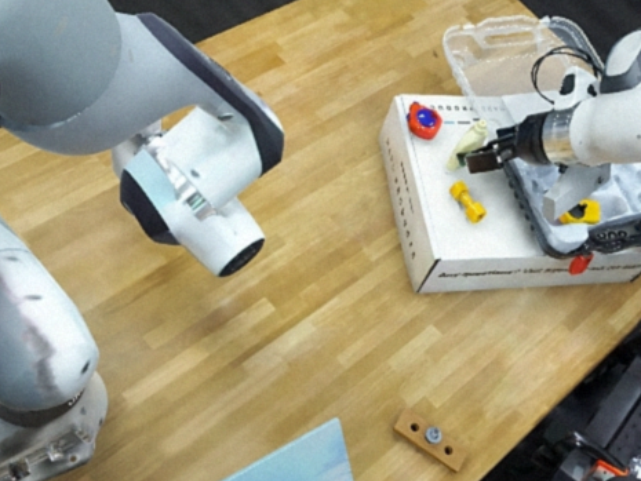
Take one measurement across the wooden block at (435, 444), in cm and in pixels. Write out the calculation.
Physical span ~ 11.5 cm
Opposite edges: (398, 418), (462, 462)
Apparent span = sqrt((462 - 398)**2 + (462 - 418)**2) = 78 px
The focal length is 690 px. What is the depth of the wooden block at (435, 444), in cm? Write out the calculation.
Distance from the camera = focal length * physical span / apparent span = 690 * 11.5 / 78 = 101.7 cm
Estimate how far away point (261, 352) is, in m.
1.043
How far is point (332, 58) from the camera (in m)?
1.331
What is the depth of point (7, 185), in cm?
106.5
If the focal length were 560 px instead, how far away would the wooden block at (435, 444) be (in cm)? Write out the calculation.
Distance from the camera = focal length * physical span / apparent span = 560 * 11.5 / 78 = 82.6 cm
